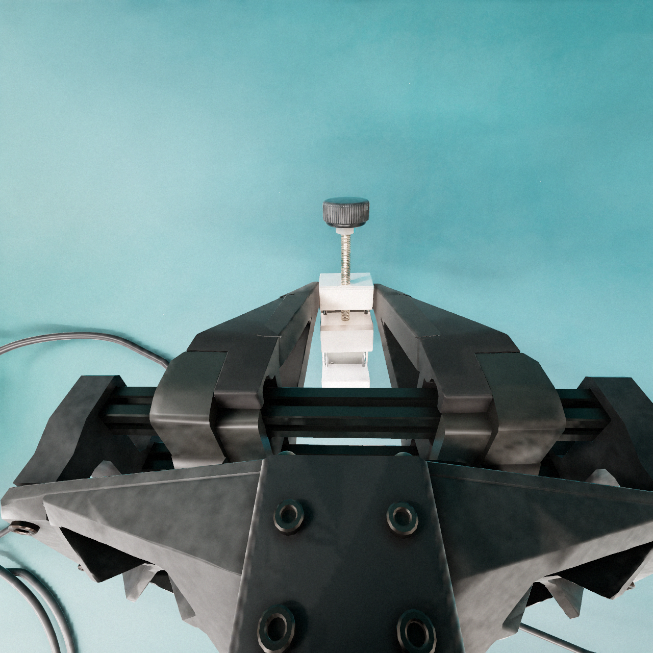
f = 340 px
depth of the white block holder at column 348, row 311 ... 16 cm
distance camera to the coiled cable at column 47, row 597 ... 28 cm
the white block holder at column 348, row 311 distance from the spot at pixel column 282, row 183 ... 11 cm
